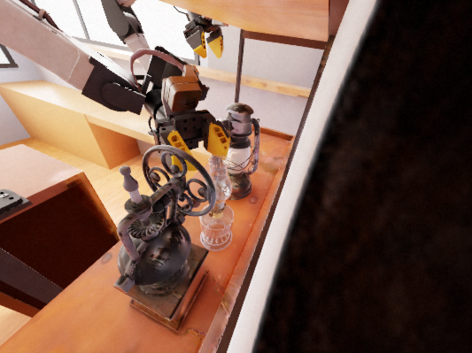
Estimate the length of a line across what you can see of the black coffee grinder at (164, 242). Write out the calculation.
Actual size ≈ 21.2 cm
Endpoints: (161, 321), (169, 146)
Apparent size = √((169 - 161)² + (321 - 146)²) = 175 px
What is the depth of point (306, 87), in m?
1.619
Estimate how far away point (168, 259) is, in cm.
19.3
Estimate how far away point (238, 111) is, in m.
0.343
